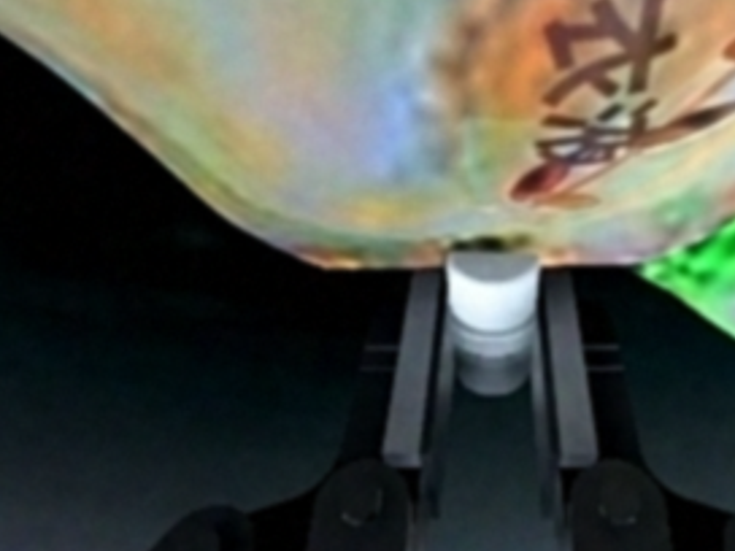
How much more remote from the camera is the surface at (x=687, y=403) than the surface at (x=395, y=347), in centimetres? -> 7.7 cm.
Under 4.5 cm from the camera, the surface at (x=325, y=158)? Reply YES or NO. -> NO.
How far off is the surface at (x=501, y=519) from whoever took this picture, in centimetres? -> 26.1 cm.
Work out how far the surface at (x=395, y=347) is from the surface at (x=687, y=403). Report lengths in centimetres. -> 13.1 cm.
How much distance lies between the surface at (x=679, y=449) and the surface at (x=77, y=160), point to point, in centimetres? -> 20.6 cm.
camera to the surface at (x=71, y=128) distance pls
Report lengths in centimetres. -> 13.6 cm.
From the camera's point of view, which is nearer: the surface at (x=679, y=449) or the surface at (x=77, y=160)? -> The surface at (x=77, y=160).
